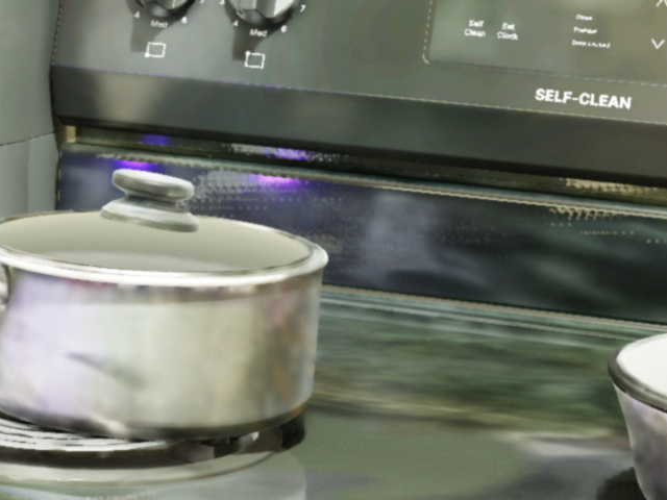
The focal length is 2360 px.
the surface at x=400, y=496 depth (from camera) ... 1.19 m.
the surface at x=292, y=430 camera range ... 1.31 m.
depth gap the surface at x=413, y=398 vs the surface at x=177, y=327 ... 0.21 m.
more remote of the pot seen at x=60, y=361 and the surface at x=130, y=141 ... The surface at x=130, y=141.
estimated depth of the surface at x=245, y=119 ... 1.64 m.
